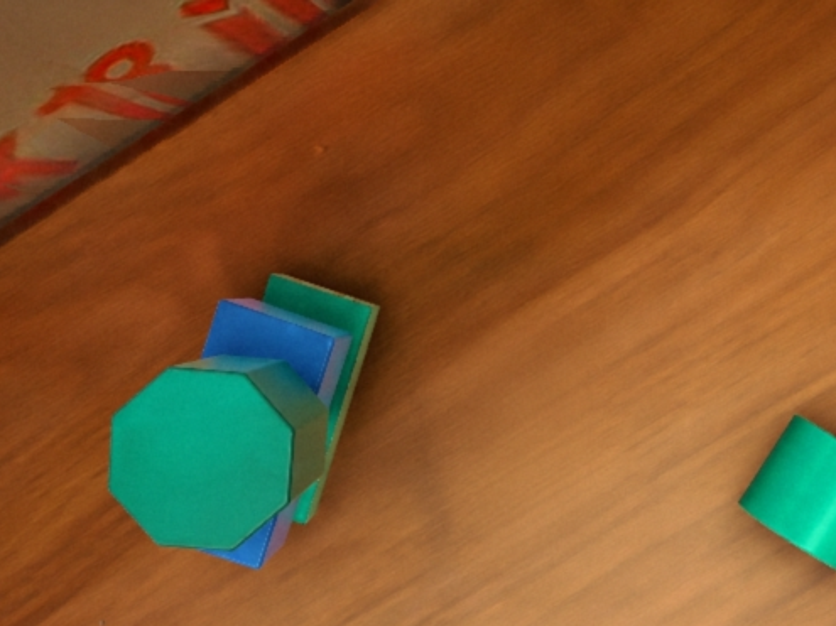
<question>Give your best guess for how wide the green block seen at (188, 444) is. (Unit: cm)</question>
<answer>5.0 cm</answer>
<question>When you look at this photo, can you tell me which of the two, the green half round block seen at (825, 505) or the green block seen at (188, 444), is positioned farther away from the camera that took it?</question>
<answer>the green half round block</answer>
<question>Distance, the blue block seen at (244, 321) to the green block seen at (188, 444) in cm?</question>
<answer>4.7 cm</answer>
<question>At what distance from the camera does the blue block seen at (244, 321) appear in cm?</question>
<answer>28.2 cm</answer>
